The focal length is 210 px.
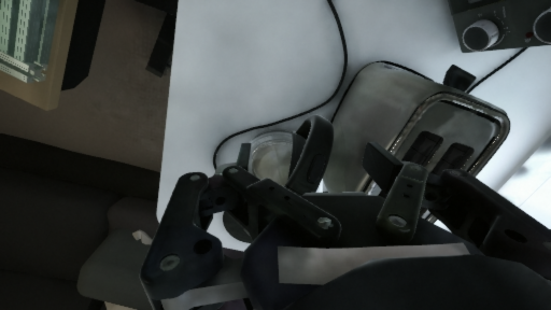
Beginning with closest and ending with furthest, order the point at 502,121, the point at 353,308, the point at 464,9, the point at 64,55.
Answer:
the point at 353,308 < the point at 502,121 < the point at 464,9 < the point at 64,55

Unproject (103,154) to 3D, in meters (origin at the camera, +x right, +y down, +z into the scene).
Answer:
(-1.028, -0.003, 1.263)

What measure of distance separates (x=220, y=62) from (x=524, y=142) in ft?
2.216

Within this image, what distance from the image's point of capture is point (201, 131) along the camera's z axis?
43.8 cm

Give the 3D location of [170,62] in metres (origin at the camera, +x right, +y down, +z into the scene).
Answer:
(-0.511, -0.448, 1.028)

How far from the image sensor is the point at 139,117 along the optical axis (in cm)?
117.2

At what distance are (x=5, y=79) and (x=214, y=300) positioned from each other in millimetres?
664

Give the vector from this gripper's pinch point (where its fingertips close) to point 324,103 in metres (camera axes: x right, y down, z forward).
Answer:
(0.071, -0.093, 0.239)

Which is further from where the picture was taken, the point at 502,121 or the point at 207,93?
the point at 207,93

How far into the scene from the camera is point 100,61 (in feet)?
3.424

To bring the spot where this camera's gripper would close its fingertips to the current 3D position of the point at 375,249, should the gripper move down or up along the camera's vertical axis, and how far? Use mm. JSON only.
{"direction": "down", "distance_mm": 35}

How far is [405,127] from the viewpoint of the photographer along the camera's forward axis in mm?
253

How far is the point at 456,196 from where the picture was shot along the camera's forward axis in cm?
11.8

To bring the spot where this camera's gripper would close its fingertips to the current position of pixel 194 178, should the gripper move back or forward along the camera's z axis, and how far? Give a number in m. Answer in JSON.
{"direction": "back", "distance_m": 0.067}

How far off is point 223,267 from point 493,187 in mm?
719

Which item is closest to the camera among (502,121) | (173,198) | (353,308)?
(353,308)

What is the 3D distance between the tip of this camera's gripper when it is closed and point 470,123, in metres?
0.233

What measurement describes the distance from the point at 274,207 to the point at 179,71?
392 mm

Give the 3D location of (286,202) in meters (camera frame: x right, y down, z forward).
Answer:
(0.004, 0.018, 0.081)

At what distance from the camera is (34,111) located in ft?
3.742

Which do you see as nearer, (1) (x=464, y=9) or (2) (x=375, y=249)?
(2) (x=375, y=249)

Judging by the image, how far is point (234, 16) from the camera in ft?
1.152

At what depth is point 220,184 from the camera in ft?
0.359

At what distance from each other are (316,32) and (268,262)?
39.4 centimetres

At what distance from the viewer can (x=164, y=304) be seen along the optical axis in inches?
2.56

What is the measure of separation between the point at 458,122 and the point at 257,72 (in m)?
0.310

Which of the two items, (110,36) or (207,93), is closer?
(207,93)
